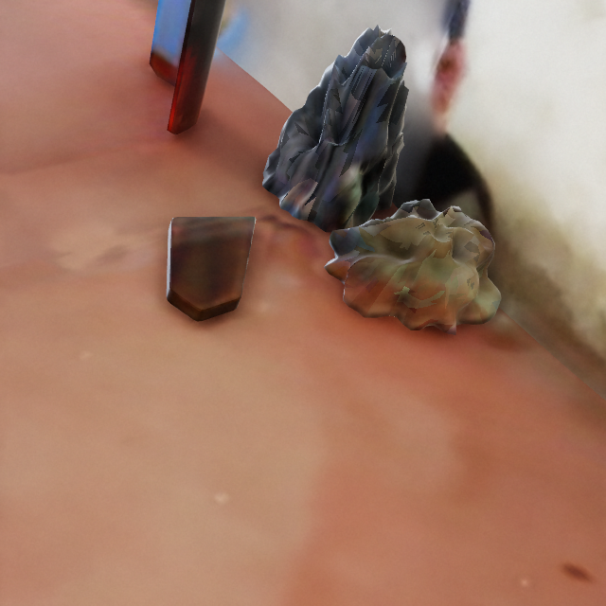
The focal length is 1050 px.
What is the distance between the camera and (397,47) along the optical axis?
601 millimetres

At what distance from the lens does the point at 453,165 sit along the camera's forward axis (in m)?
0.655

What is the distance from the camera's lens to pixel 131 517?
0.417m

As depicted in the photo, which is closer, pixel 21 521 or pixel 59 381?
pixel 21 521

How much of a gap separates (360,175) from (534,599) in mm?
272

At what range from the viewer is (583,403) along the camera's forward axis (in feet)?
1.893

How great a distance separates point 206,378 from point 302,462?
62 millimetres

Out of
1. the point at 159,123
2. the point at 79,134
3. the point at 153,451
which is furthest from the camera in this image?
the point at 159,123

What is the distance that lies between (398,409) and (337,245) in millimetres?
126

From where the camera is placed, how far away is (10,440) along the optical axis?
1.402 ft

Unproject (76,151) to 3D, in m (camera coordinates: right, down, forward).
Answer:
(-0.130, -0.087, 0.607)

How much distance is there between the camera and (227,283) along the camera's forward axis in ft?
1.777

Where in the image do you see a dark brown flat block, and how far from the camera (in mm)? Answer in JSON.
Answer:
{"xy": [217, 251], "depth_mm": 561}

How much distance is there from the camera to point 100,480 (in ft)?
1.399

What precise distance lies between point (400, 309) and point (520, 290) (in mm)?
87

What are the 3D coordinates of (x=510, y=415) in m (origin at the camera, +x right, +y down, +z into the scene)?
(0.108, 0.058, 0.548)

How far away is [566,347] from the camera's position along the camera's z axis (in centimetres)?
60.5

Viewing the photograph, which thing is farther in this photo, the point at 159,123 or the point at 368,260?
the point at 159,123

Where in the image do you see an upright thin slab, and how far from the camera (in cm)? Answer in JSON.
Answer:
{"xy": [195, 26], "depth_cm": 60.6}
